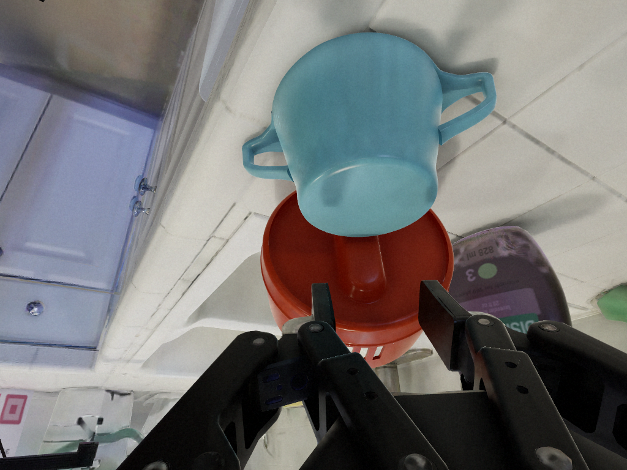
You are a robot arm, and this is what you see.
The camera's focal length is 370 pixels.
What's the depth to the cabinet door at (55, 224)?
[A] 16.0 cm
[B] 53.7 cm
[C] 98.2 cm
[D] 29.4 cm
C

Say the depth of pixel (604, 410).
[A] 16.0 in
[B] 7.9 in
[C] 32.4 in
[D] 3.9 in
D

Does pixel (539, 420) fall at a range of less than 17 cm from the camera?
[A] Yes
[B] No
A

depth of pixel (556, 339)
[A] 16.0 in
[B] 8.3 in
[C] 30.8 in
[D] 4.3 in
D

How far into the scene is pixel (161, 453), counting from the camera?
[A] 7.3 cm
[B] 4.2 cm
A

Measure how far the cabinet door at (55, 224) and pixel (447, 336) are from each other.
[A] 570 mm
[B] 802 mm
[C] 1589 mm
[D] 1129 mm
D

